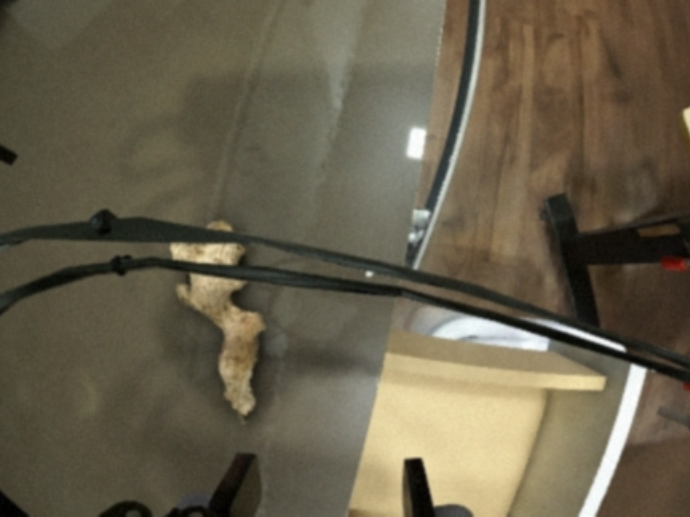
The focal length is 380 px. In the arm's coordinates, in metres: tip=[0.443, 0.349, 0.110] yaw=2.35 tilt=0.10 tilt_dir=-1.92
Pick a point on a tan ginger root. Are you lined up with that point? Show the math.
Tan ginger root: at (238, 353)
Spot straight below the gripper: (346, 408)
Offset right in the picture ≈ -0.057 m
Offset up in the picture ≈ 0.033 m
Picture right, in the arm's axes = (cos(yaw), sin(yaw)) = (cos(2.35), sin(2.35)) = (-0.703, 0.711)
Picture up, in the arm's axes = (-sin(yaw), cos(yaw)) = (-0.711, -0.703)
Move = offset right × picture right + offset up × picture up = -0.057 × (-0.703, 0.711) + 0.033 × (-0.711, -0.703) = (0.017, -0.064) m
Goal = tip + move = (0.443, 0.349) + (0.017, -0.064) = (0.460, 0.285) m
Length of the move = √(0.017² + (-0.064)²) = 0.066 m
Lined up (within 0.02 m)? 0.066 ≥ 0.02, so no
